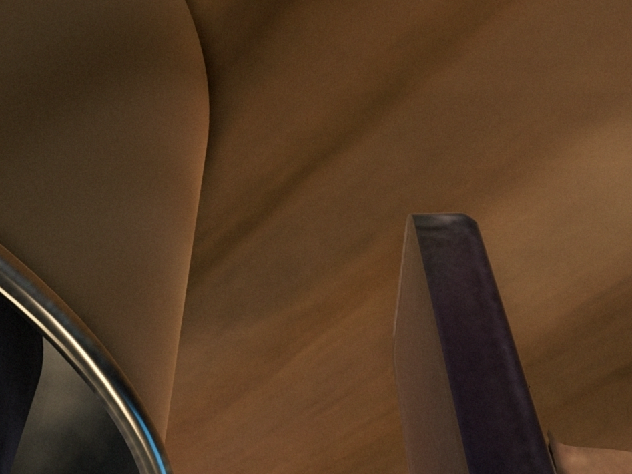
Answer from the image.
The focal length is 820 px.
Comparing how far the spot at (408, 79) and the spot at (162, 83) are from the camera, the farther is the spot at (408, 79).
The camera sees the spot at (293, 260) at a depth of 139 millimeters.
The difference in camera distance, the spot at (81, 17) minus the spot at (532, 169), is -52 millimeters.
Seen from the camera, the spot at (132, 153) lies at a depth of 76 millimeters.
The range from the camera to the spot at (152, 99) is 85 millimeters.
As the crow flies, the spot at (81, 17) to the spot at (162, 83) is 14 millimeters.
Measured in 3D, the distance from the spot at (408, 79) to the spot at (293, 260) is 38 millimeters.
